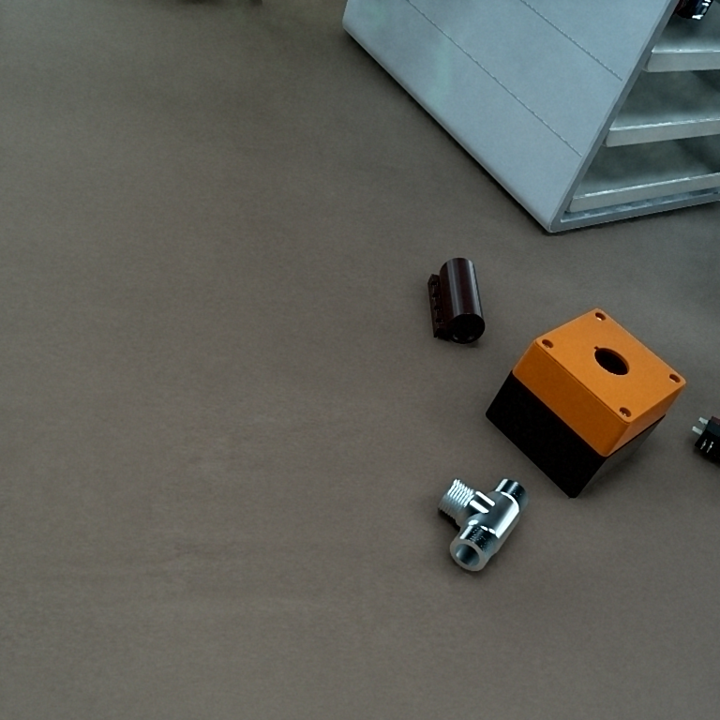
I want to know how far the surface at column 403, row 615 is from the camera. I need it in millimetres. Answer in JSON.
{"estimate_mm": 418}
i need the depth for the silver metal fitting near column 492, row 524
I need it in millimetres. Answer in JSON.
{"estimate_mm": 445}
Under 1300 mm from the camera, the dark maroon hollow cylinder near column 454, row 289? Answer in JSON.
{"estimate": true}
